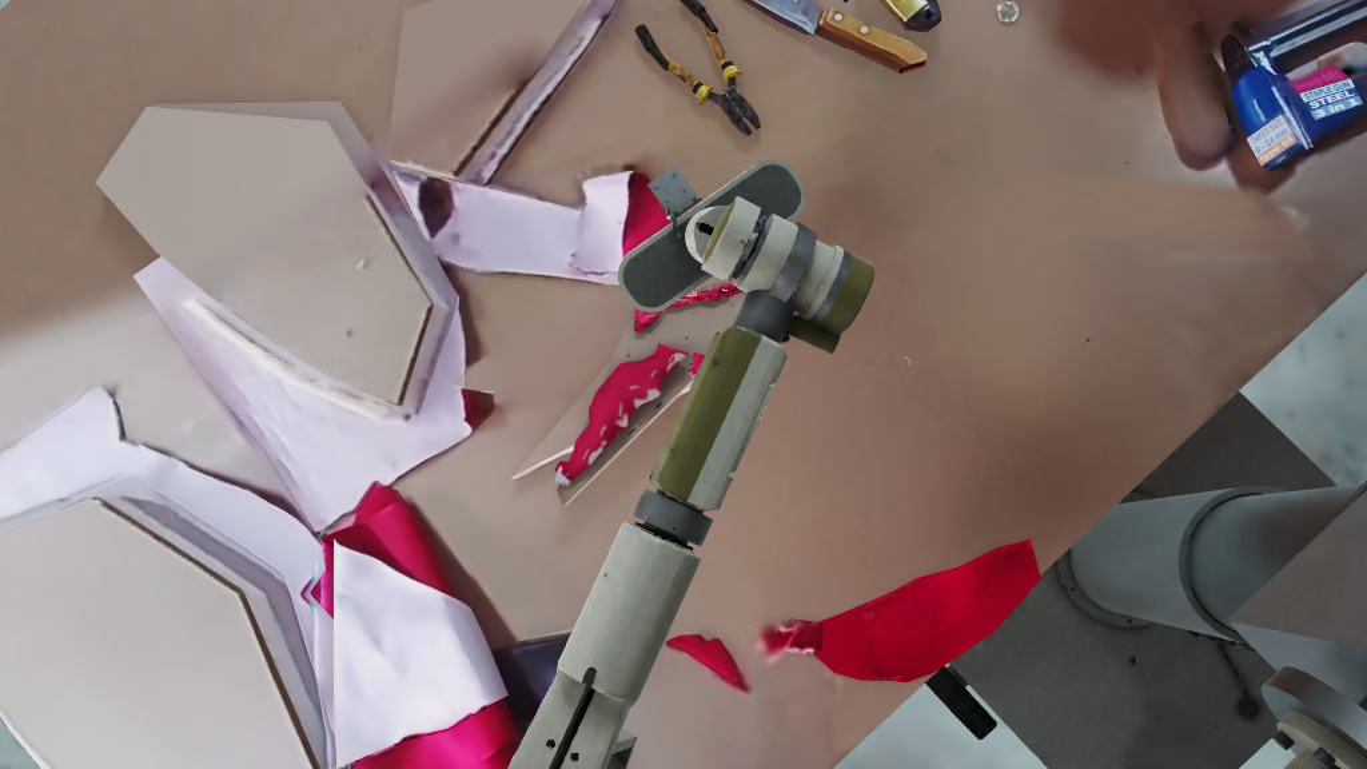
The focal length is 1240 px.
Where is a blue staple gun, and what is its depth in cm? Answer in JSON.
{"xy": [1271, 68], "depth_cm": 119.2}
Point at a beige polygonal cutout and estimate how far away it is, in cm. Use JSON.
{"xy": [361, 310], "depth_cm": 126.6}
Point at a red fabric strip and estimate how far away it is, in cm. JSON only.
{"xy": [871, 645], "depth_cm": 119.7}
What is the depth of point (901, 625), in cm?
119.6
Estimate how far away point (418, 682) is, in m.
1.22
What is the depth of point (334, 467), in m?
1.28
